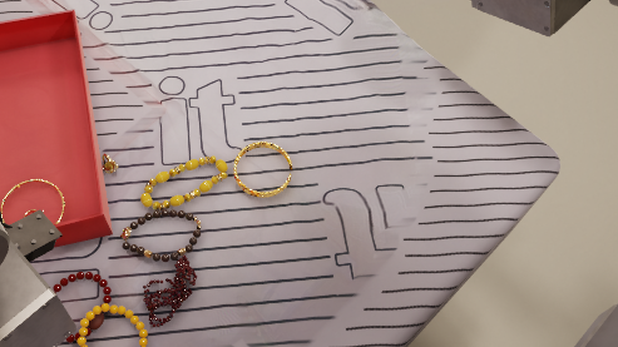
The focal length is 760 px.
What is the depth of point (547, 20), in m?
0.646
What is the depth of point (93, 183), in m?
0.749
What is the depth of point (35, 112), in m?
0.789
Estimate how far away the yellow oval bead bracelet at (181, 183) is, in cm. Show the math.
Real span ≈ 9.1 cm
Edge pixels: (141, 200), (226, 165)
Apparent span = √((226 - 141)² + (200 - 165)²) = 92 px
Distance from the camera = focal length · real span / apparent span = 760 · 9.1 / 92 = 75.2 cm
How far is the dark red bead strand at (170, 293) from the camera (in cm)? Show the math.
Real span ≈ 5.7 cm
Edge pixels: (149, 315), (194, 269)
Apparent span = √((194 - 149)² + (315 - 269)²) = 64 px
Distance from the camera = focal length · real span / apparent span = 760 · 5.7 / 64 = 67.7 cm
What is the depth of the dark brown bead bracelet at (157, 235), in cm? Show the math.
Real span ≈ 7.5 cm
Edge pixels: (121, 235), (200, 235)
Apparent span = 200 - 121 = 79 px
Distance from the camera = focal length · real span / apparent span = 760 · 7.5 / 79 = 72.2 cm
